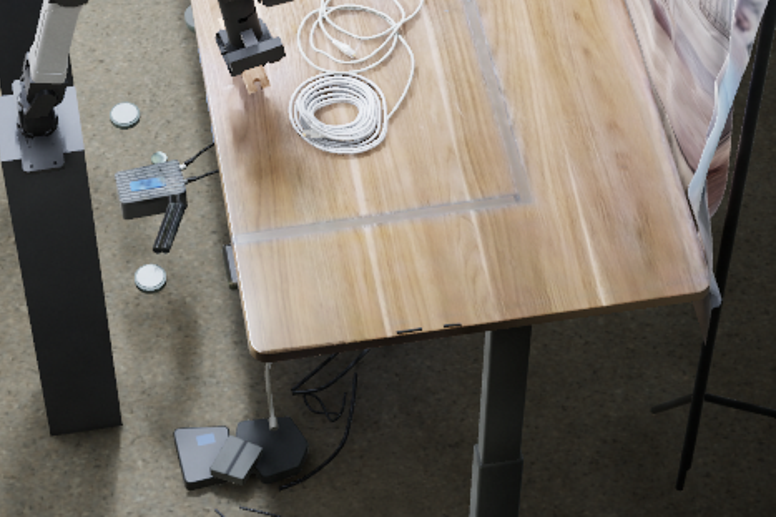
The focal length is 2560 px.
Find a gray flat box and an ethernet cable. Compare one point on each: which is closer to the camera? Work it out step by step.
Gray flat box: pixel (198, 457), depth ≈ 486.8 cm
Ethernet cable: pixel (306, 118), depth ≈ 425.3 cm
Depths: 425.3 < 486.8
Answer: ethernet cable
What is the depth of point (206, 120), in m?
5.419
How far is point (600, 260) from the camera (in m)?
4.094
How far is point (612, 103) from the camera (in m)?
4.292
